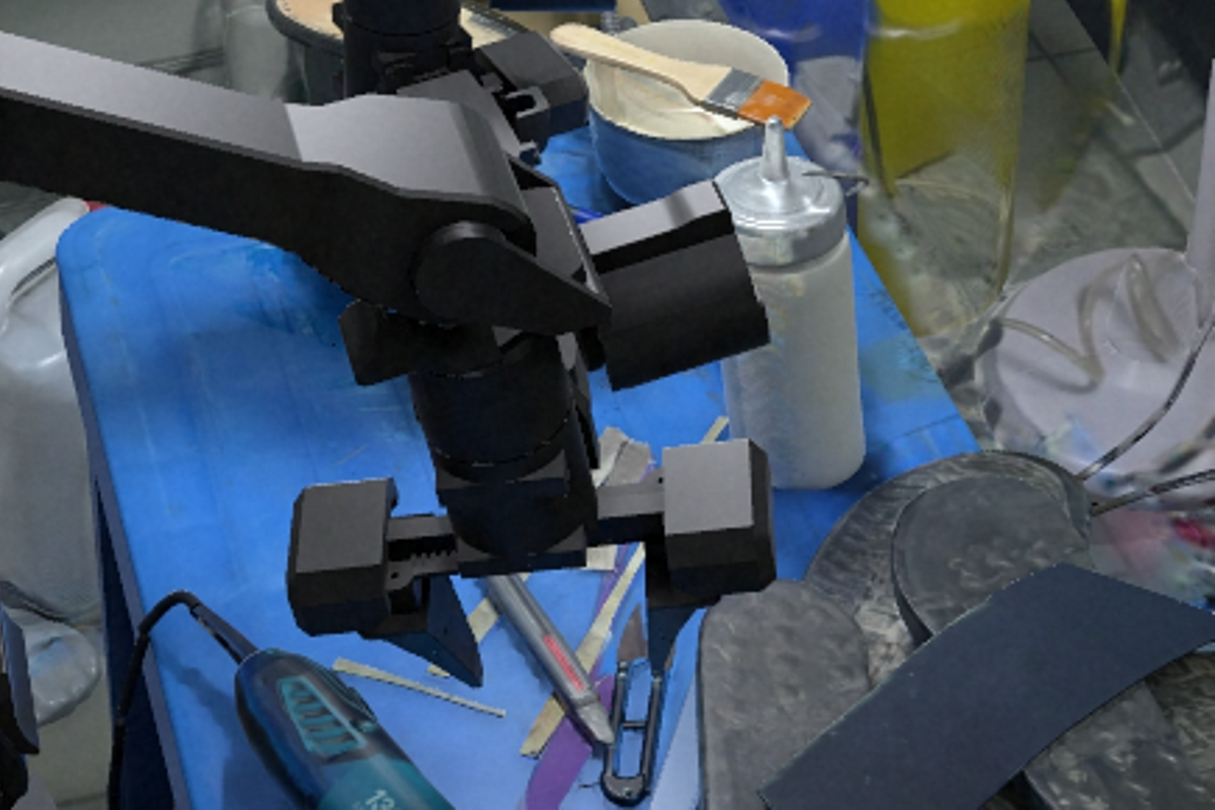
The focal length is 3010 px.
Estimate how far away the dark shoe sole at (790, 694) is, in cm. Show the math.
True size ≈ 7.3 cm
Opposite edges: (695, 694), (867, 694)
Apparent size = 867 − 695 = 172 px
Depth = focal length × true size / apparent size = 3010 × 7.3 / 172 = 127.8 cm
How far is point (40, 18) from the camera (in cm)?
234.0
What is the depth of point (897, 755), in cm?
124.6
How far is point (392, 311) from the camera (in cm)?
104.1
